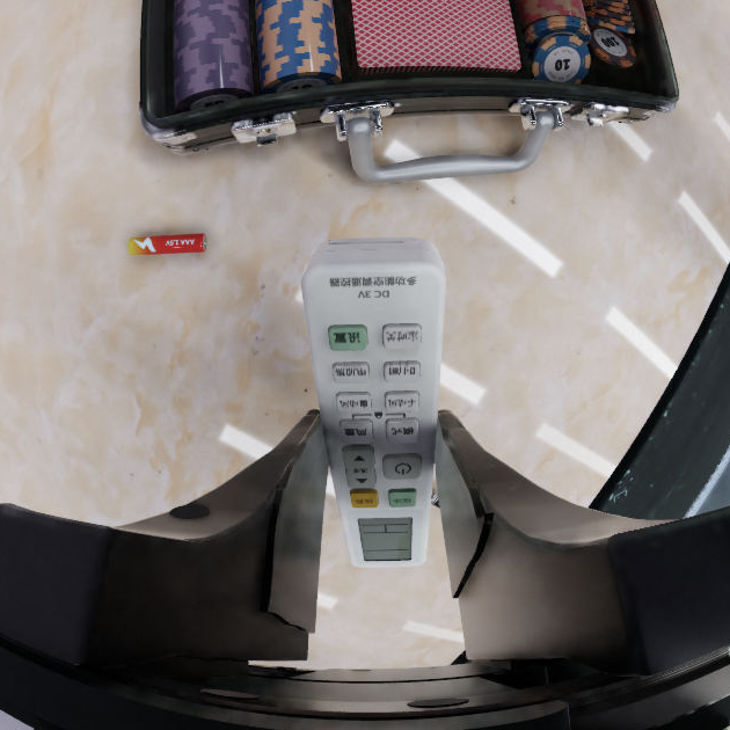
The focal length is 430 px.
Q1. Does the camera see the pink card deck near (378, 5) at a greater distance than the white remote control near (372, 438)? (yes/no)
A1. yes

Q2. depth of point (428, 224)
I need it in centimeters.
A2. About 22.2cm from the camera.

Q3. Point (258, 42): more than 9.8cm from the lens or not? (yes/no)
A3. yes

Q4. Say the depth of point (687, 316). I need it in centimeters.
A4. 25.5cm.

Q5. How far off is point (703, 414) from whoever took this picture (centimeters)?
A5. I'd estimate 27.6cm.

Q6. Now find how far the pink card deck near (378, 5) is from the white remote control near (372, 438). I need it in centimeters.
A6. Best guess: 20.8cm.

